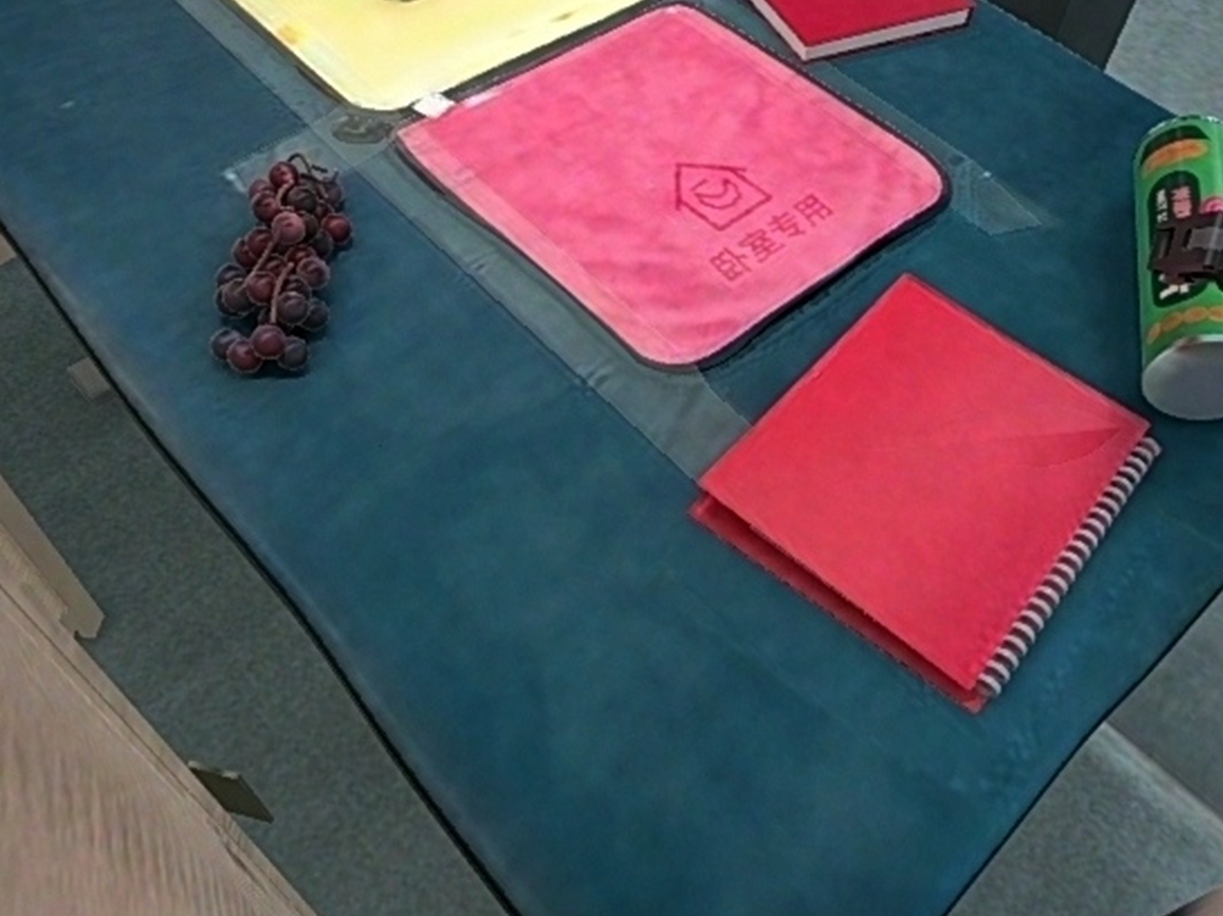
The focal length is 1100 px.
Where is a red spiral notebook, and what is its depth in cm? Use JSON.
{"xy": [838, 488], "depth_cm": 58.5}
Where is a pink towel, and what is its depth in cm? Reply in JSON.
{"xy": [553, 117], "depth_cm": 77.4}
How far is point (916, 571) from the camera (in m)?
0.562
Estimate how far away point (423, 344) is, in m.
0.646
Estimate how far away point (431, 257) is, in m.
0.689
